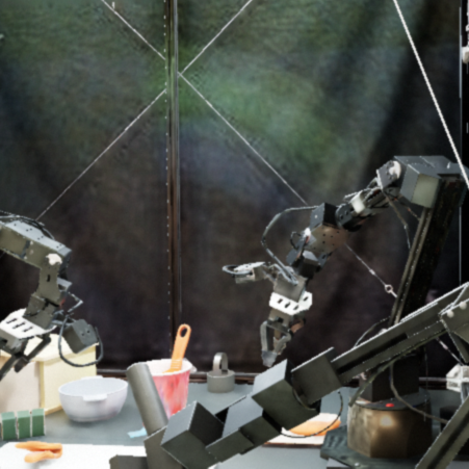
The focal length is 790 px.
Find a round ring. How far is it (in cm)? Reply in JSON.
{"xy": [222, 383], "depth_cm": 158.4}
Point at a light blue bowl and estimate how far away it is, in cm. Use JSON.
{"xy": [89, 402], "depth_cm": 139.3}
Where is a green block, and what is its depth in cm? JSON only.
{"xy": [5, 432], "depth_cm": 131.9}
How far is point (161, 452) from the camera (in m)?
0.735
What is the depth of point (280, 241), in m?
1.643
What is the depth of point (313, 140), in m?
1.620
